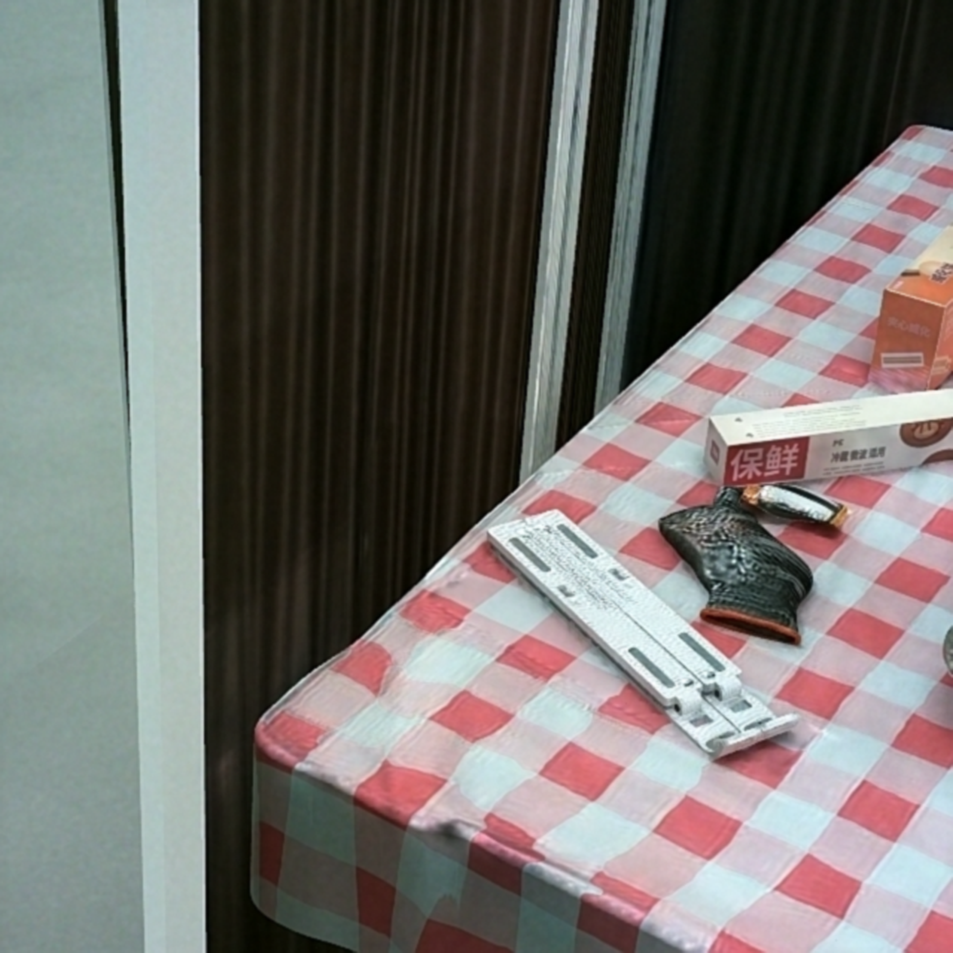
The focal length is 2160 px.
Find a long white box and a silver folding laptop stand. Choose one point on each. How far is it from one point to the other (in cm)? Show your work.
Long white box: at (849, 437), depth ≈ 159.1 cm
Silver folding laptop stand: at (691, 693), depth ≈ 135.1 cm
Difference in the image plane ≈ 21.6 cm
Depth difference = 159.1 - 135.1 = 24.0 cm
Total distance = √(difference in the image plane² + depth difference²) = √(21.6² + 24.0²) = 32.3 cm
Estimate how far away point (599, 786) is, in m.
1.291
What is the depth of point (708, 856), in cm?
124.3
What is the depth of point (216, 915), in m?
1.654
